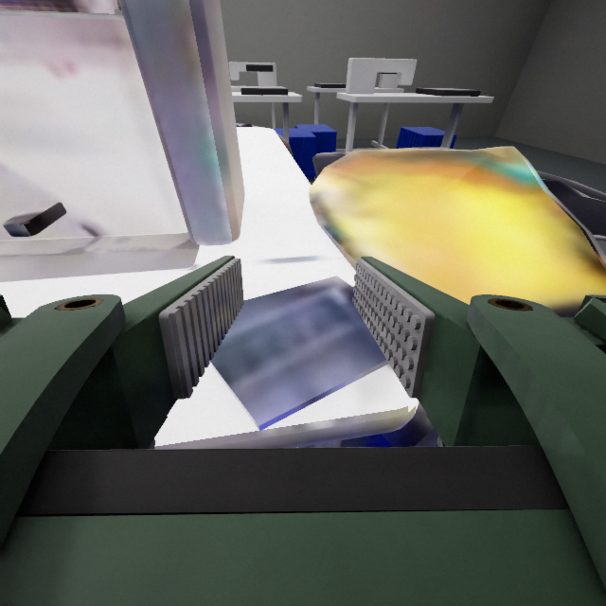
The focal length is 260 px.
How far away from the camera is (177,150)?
0.562 ft

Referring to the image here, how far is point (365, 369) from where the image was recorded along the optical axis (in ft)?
0.407

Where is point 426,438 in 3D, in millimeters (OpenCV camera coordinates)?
(85, 94, 180)

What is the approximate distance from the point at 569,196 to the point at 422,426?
126.5 centimetres

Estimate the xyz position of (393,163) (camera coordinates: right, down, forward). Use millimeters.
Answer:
(120, -185, 345)

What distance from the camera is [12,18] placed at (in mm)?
146

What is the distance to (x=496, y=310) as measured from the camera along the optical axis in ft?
0.133

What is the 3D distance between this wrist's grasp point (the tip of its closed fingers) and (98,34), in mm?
194

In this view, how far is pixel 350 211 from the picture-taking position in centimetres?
26.5

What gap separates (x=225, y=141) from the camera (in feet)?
0.594

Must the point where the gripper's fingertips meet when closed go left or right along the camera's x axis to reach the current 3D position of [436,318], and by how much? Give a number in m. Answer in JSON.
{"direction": "right", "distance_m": 0.030}

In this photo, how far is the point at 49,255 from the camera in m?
0.208

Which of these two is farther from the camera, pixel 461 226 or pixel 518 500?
pixel 461 226

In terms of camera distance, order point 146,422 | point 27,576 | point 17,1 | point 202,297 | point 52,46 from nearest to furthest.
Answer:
point 27,576, point 146,422, point 202,297, point 17,1, point 52,46

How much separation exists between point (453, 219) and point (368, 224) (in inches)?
3.08

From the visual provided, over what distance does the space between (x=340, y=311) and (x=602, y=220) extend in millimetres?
1135

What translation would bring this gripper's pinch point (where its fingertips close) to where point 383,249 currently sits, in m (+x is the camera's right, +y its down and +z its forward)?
(0.067, -0.033, 0.090)

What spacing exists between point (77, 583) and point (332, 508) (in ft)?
0.049

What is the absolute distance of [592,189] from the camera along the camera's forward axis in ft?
3.446

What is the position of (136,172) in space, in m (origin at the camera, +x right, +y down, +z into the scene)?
(-0.130, -0.102, 0.203)

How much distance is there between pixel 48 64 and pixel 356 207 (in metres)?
0.243

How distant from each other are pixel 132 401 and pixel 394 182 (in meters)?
0.328

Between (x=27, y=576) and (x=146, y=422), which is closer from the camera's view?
(x=27, y=576)

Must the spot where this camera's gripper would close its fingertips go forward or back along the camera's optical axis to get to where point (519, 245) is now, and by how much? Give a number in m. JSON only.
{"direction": "forward", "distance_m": 0.088}

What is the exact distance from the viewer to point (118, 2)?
137 millimetres

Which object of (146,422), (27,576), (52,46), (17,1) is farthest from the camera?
(52,46)
